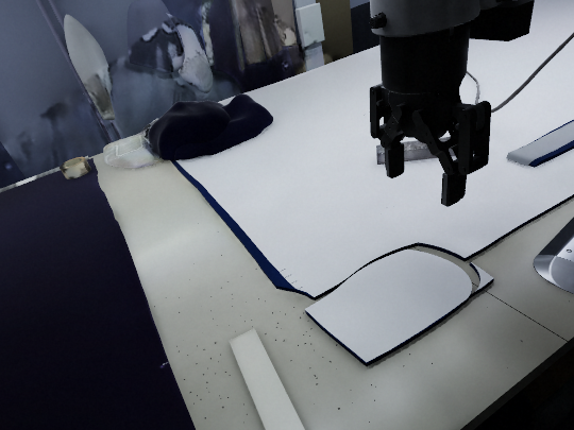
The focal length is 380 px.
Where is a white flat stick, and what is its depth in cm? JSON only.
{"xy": [282, 429], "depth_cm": 54.2}
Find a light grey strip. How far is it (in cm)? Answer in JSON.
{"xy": [555, 145], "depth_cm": 97.0}
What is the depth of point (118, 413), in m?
0.627
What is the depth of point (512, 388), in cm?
53.8
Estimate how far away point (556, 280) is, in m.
0.656
